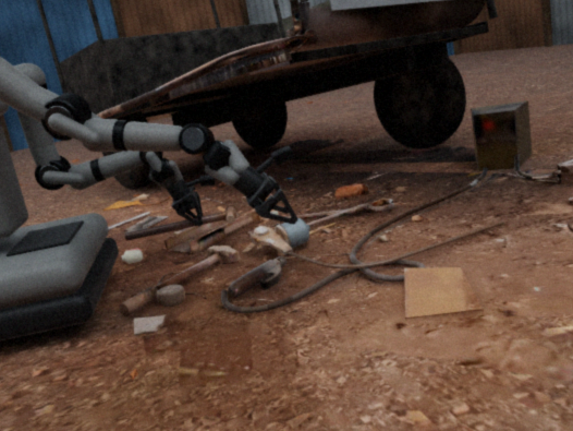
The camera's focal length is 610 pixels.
The photo places the tan sheet at (421,285) at a depth of 1.31 m.
In the comparison between the point at (87,111) and the point at (571,343), the closer to the camera is the point at (571,343).
Comparing how far the point at (422,346) and the grey rounded block at (166,292) are from the camera, the nearer is the point at (422,346).
The depth of the dark grey electrode holder at (253,278) is 1.48 m.
